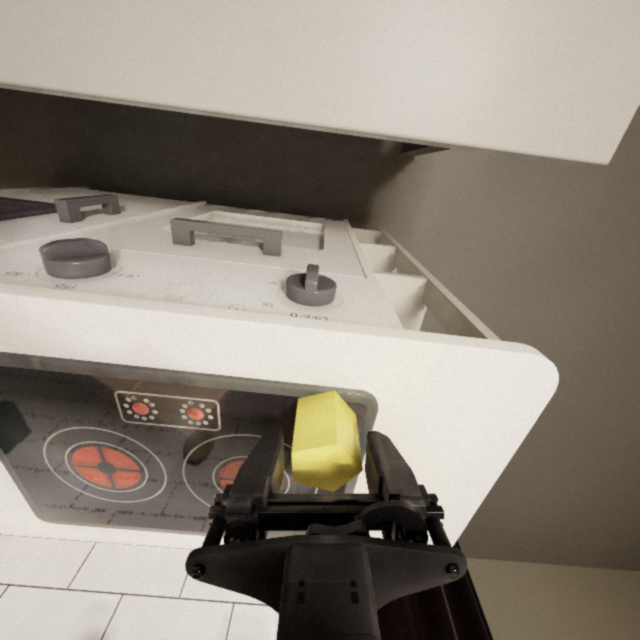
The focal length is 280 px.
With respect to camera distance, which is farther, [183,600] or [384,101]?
[183,600]

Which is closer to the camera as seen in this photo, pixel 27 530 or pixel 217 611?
pixel 217 611

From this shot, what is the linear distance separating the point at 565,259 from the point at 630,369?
0.47 m

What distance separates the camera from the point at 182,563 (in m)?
0.27

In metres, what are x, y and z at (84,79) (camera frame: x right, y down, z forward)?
(-0.169, -0.173, 0.201)

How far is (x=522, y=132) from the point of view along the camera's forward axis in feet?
0.69

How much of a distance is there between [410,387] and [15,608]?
1.223 ft

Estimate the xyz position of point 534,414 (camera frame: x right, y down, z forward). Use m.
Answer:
(0.145, 0.064, 0.188)

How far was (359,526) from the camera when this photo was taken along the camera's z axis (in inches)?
4.07

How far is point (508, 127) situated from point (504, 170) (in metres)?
0.51

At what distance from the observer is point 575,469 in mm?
1062

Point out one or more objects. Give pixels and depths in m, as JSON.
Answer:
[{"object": "yellow block", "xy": [327, 423], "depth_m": 0.154}, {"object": "oven door", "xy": [324, 247], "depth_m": 0.375}, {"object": "oven knob", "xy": [81, 253], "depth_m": 0.206}]

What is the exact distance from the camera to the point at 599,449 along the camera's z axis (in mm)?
1008

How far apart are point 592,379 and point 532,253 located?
504mm

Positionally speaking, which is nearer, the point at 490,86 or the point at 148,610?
the point at 490,86

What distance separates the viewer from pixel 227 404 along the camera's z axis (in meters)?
0.18

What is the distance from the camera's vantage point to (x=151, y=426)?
0.636 feet

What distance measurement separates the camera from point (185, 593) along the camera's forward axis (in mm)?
252
